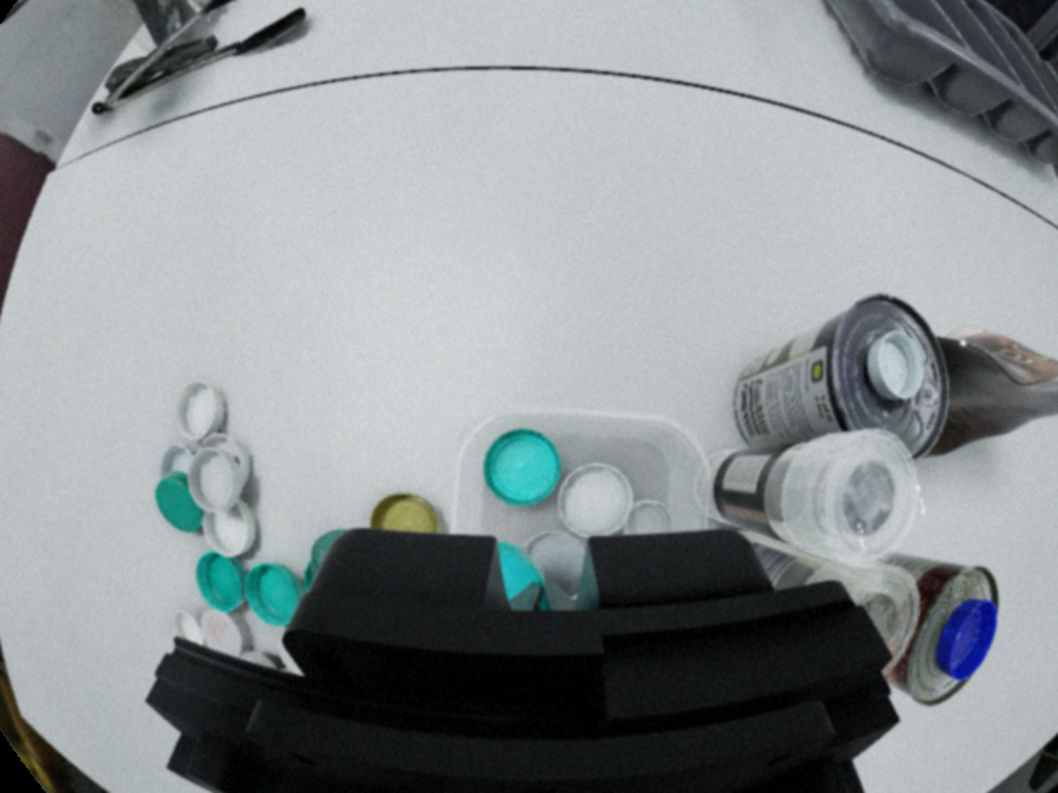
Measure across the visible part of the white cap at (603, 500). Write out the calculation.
Actual size: about 4.0 cm
Endpoints: (558, 500), (632, 500)
Apparent size = 632 - 558 = 74 px
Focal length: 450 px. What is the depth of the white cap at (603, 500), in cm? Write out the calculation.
Depth = focal length * actual size / apparent size = 450 * 4.0 / 74 = 24.3 cm
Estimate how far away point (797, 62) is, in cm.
32.1
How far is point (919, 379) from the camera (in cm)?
14.3
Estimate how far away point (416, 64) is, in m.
0.30
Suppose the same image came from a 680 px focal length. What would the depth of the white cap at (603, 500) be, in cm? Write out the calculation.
Depth = focal length * actual size / apparent size = 680 * 4.0 / 74 = 36.8 cm
